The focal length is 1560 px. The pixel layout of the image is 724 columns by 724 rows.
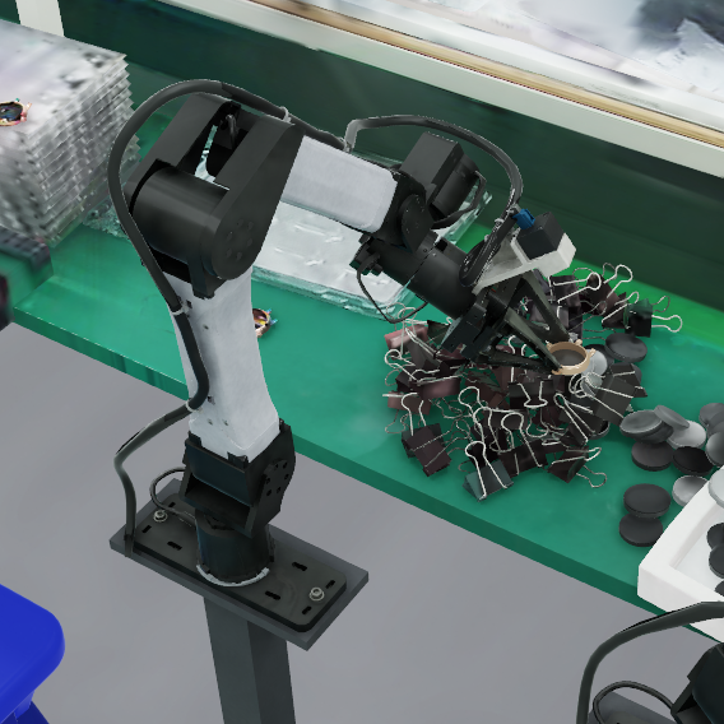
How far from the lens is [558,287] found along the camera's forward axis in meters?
1.643

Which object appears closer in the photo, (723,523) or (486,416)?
(723,523)

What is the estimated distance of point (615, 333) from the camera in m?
1.620

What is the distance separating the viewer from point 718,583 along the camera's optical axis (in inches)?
53.31

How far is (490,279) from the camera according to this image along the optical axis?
1383mm

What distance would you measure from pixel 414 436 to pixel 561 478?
0.145m

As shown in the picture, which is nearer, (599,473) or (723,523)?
(723,523)

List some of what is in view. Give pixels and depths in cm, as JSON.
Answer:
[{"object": "disc", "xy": [659, 458], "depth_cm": 148.5}]

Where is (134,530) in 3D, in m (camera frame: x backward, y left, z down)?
(-1.411, 0.206, 0.153)

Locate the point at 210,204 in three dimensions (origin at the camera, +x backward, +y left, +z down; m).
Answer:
(-1.116, 0.107, -0.112)

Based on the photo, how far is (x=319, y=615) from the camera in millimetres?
1342

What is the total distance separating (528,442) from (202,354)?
39.5cm

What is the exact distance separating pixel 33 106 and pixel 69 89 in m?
0.048

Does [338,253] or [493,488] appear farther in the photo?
[338,253]

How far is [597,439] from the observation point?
151.7 centimetres

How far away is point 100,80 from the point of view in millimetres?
1791

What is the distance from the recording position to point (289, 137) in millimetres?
1137

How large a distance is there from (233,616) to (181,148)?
18.70 inches
